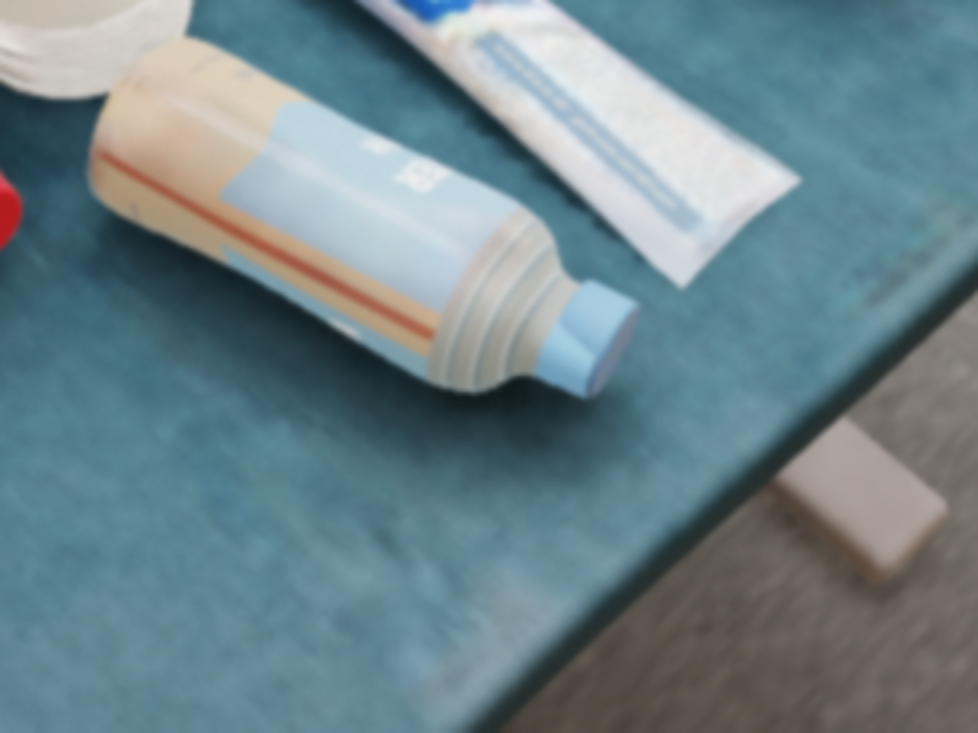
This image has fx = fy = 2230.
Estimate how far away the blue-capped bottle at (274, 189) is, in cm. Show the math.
Actual span ≈ 15.3 cm
Endpoints: (105, 103), (588, 350)
Span in pixels = sqrt((588 - 105)^2 + (350 - 103)^2) = 542 px
Depth = focal length * actual span / span in pixels = 2230 * 15.3 / 542 = 63.0 cm
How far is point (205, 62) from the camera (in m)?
0.639
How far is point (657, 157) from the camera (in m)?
0.680
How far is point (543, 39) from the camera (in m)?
0.689
